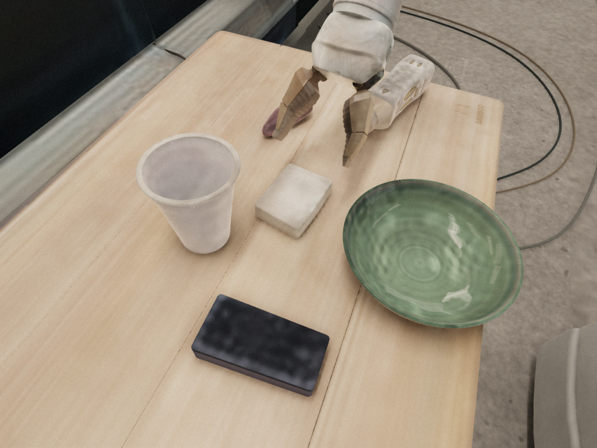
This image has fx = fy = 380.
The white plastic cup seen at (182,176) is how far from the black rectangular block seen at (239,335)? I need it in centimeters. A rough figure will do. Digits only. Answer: 20
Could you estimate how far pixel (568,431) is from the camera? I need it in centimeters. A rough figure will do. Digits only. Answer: 63
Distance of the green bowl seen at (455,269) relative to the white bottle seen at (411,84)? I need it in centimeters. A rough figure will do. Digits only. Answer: 33
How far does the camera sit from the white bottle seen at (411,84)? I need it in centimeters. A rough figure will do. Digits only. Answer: 64
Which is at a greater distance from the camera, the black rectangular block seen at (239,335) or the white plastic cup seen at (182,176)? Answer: white plastic cup
